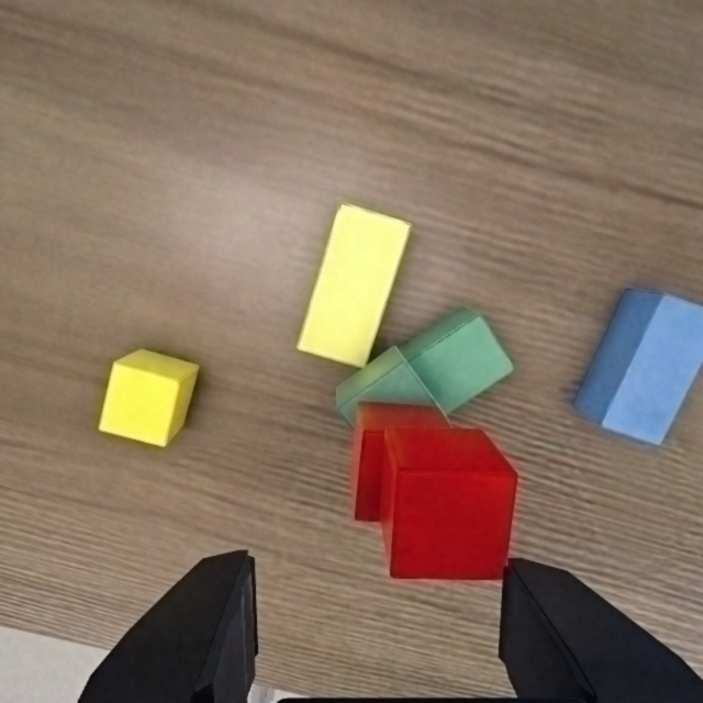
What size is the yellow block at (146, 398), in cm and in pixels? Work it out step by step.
True span ≈ 4.0 cm
Edges: (136, 440), (159, 353)
Span in pixels = sqrt((159 - 136)^2 + (440 - 353)^2) = 90 px
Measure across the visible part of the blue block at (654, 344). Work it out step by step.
True span ≈ 6.0 cm
Edges: (615, 431), (677, 296)
Span in pixels = sqrt((677 - 615)^2 + (431 - 296)^2) = 149 px
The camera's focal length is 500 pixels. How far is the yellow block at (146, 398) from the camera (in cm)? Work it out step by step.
Depth = focal length * true span / span in pixels = 500 * 4.0 / 90 = 22.2 cm
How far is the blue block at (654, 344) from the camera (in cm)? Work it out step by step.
Depth = focal length * true span / span in pixels = 500 * 6.0 / 149 = 20.1 cm
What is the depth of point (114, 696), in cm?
6.4
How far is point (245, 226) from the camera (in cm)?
21.8
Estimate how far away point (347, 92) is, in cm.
20.9
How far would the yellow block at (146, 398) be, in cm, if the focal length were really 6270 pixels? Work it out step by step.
Depth = focal length * true span / span in pixels = 6270 * 4.0 / 90 = 278.7 cm
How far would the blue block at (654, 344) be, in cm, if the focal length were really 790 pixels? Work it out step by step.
Depth = focal length * true span / span in pixels = 790 * 6.0 / 149 = 31.8 cm
